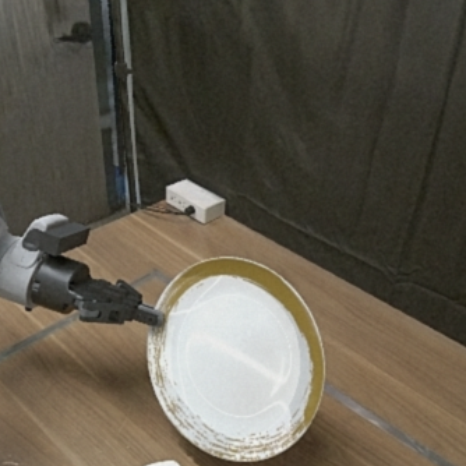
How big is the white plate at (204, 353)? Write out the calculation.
Actual span ≈ 26.2 cm
Edge pixels: (203, 261), (268, 457)
Span in pixels = √((268 − 203)² + (457 − 261)²) = 206 px
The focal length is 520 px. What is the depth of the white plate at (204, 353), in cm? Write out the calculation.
Depth = focal length × actual span / span in pixels = 520 × 26.2 / 206 = 66.1 cm
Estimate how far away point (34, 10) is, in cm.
205.6
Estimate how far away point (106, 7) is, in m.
2.211
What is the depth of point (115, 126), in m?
2.505
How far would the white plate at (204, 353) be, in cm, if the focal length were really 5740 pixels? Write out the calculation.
Depth = focal length × actual span / span in pixels = 5740 × 26.2 / 206 = 730.0 cm
